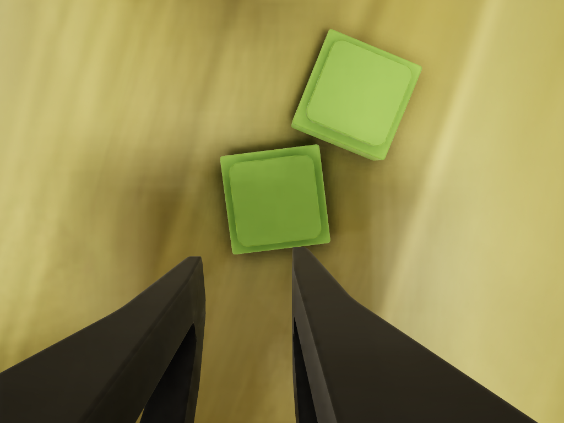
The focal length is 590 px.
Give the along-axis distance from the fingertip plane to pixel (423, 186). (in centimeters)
around 8.2 centimeters
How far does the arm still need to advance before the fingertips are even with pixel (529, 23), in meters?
around 0.108 meters
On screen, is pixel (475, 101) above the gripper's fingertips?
yes
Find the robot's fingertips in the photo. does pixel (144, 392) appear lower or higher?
lower
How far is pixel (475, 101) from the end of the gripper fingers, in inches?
around 4.8 inches
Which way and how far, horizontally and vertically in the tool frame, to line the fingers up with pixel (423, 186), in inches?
2.2 inches to the right, 0.9 inches down
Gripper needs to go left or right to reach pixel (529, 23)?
right
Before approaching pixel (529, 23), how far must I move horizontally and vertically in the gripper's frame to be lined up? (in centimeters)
9.2 centimeters to the right, 2.7 centimeters up
